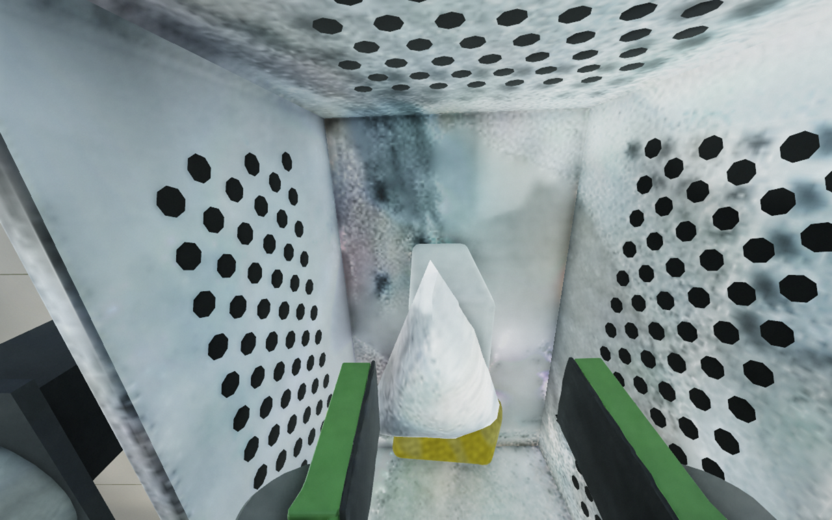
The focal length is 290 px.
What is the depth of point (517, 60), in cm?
8.4
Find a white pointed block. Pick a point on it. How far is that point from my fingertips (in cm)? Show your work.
Where the fingertips would meet: at (466, 389), depth ≈ 8.9 cm
White pointed block: at (428, 388), depth ≈ 8.8 cm
Forward = object depth − fingertip depth = 8.8 − 8.9 = -0.1 cm
Right of the fingertips ≈ -1.1 cm
Down from the fingertips ≈ -0.1 cm
Total distance = √(forward² + right² + down²) = √((-0.1)² + (-1.1)² + (-0.1)²) = 1.1 cm
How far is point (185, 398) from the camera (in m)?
0.071
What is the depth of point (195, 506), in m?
0.074
